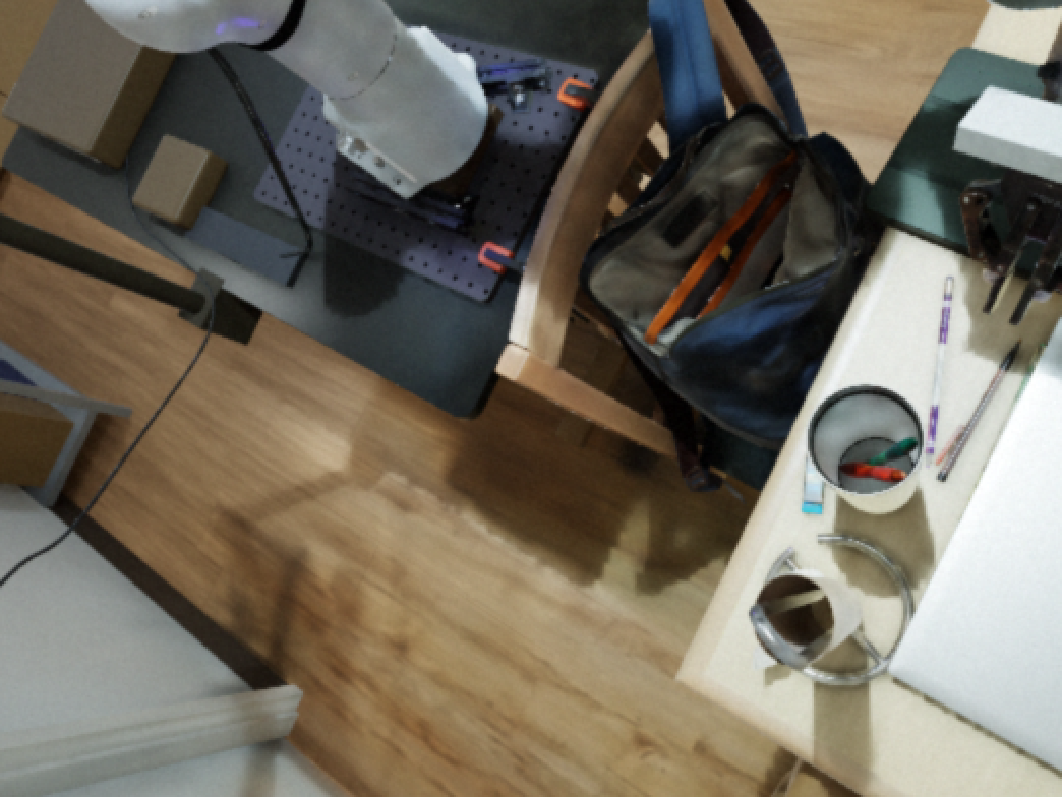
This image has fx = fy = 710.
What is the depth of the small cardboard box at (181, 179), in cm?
104.7
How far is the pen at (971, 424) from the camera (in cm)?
63.5
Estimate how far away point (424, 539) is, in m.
1.75
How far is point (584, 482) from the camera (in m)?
1.62
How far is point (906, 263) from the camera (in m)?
0.69
